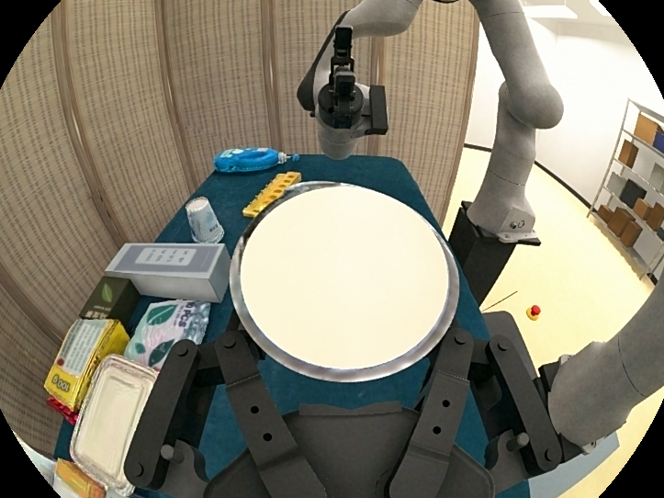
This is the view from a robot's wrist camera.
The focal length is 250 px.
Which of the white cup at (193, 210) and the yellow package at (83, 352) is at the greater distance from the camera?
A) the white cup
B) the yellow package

A

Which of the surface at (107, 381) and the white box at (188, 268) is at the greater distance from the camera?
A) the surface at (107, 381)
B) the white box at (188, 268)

B

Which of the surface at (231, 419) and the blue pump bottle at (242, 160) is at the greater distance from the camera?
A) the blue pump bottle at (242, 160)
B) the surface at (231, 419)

A

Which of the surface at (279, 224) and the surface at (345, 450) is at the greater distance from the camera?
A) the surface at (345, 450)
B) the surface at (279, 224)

B

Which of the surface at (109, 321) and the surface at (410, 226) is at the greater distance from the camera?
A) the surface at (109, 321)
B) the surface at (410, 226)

A

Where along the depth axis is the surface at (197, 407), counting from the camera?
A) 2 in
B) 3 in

B

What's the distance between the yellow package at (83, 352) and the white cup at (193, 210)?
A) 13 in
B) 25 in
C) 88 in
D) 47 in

A

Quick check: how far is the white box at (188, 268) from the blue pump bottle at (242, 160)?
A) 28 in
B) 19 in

B

